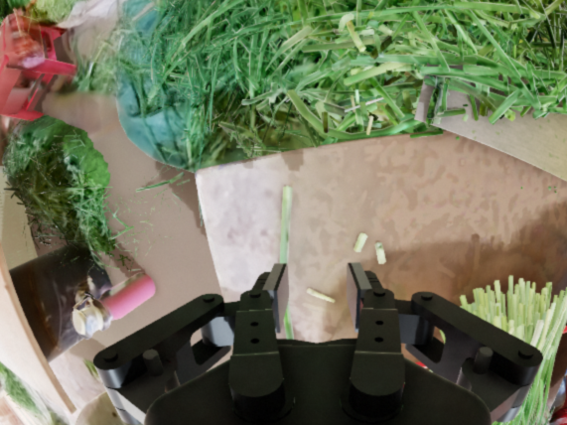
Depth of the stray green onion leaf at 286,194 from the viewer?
252mm

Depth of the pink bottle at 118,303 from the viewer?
576mm

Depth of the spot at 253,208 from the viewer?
266mm

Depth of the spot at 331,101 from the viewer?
259mm

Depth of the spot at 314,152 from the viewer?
242mm

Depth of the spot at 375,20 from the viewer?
210mm

